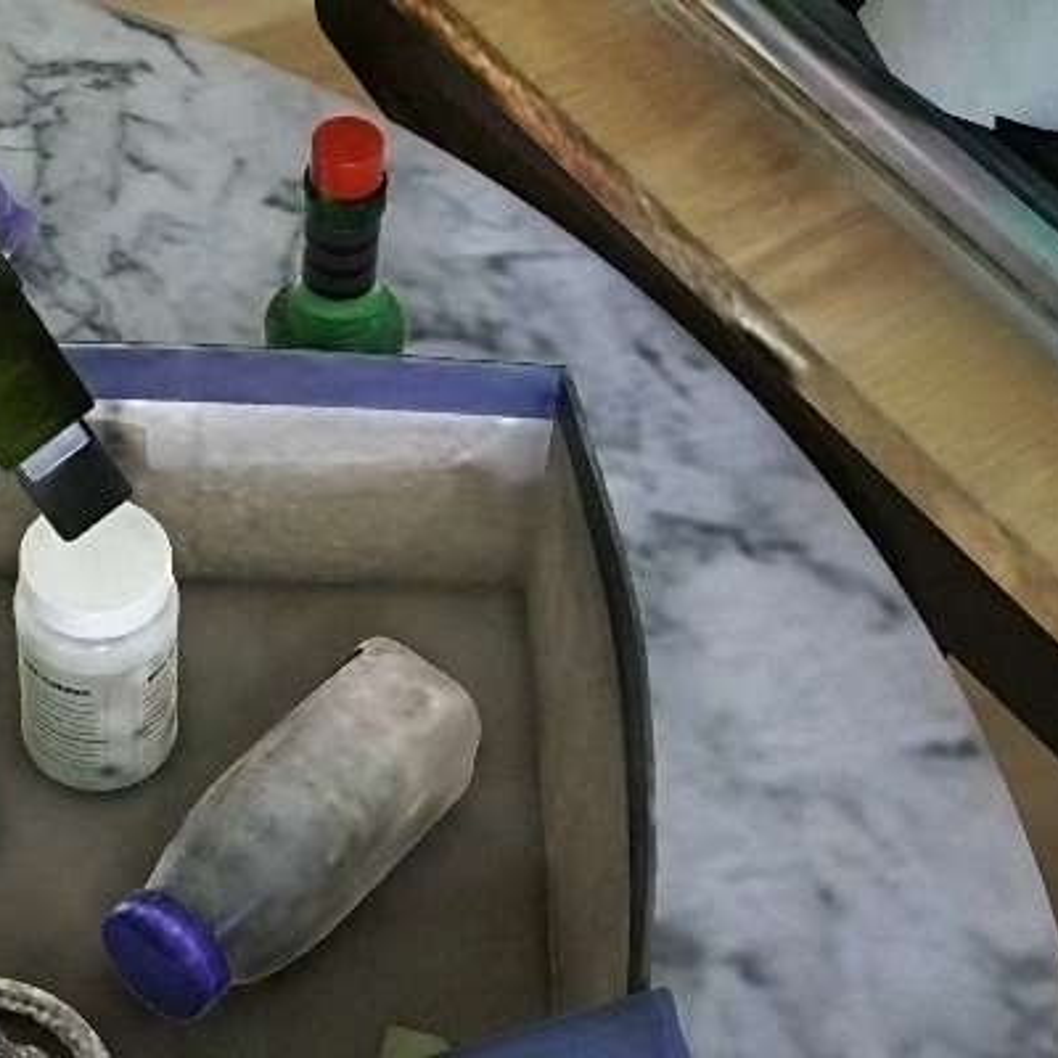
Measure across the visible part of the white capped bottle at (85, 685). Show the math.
Real size ≈ 5.0 cm
Opposite edges: (21, 689), (177, 681)
Size in the image = √((177 - 21)² + (689 - 681)²) = 156 px
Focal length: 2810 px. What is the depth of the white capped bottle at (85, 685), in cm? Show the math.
Depth = focal length · real size / size in the image = 2810 · 5.0 / 156 = 90.1 cm
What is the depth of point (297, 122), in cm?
114.4
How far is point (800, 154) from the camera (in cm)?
107.3
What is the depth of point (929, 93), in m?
1.024
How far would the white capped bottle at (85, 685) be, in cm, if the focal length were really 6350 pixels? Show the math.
Depth = focal length · real size / size in the image = 6350 · 5.0 / 156 = 203.5 cm
